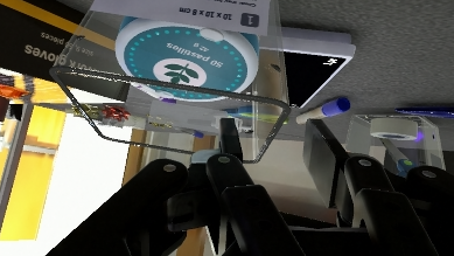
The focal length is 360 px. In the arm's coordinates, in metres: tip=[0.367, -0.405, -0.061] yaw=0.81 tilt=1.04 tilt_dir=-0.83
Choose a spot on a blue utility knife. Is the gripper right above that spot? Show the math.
Blue utility knife: at (435, 111)
Going straight down, the gripper lands at: (271, 114)
Gap right in the picture: about 0.201 m
Gap up in the picture: about -0.198 m
Picture right, in the arm's axes = (cos(yaw), sin(yaw)) = (cos(0.81), sin(0.81)) = (0.689, 0.724)
Picture up, in the arm's axes = (-sin(yaw), cos(yaw)) = (-0.724, 0.689)
Move = gap right * picture right + gap up * picture up = 0.201 * (0.689, 0.724) + (-0.198) * (-0.724, 0.689) = (0.282, 0.009) m
Goal = tip + move = (0.367, -0.405) + (0.282, 0.009) = (0.649, -0.396) m
Distance to move = sqrt(0.282^2 + 0.009^2) = 0.282 m
Lined up (within 0.02 m)? 0.282 >= 0.02, so no
